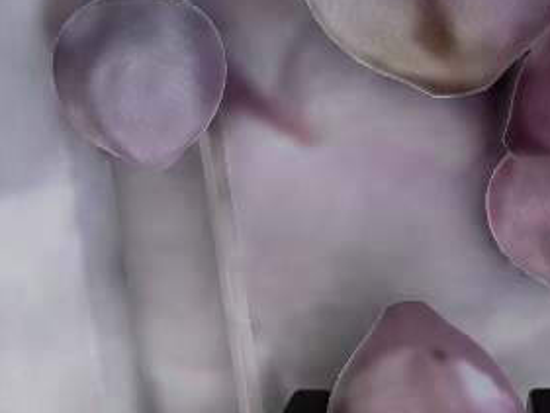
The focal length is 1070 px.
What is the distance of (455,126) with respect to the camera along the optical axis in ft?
0.488

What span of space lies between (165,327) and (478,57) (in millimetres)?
63

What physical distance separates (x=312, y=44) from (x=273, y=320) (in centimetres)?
3.9

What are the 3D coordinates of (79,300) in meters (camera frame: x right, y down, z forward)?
(-0.027, 0.013, 0.155)

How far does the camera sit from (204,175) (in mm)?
159

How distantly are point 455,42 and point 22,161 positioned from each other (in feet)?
0.215

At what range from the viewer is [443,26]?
0.123m

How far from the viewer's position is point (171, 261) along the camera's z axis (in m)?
0.160

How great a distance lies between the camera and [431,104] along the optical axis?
14.9 centimetres

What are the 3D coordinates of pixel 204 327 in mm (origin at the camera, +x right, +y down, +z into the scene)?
(-10, 18, 159)

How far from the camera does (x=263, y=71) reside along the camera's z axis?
15.2 cm

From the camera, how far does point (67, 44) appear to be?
14.1 cm

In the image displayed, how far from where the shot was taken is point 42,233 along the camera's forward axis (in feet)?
0.511

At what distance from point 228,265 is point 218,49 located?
3.0 cm

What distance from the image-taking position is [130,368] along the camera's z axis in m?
0.158

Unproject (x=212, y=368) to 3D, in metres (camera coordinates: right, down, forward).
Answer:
(-0.009, 0.024, 0.159)
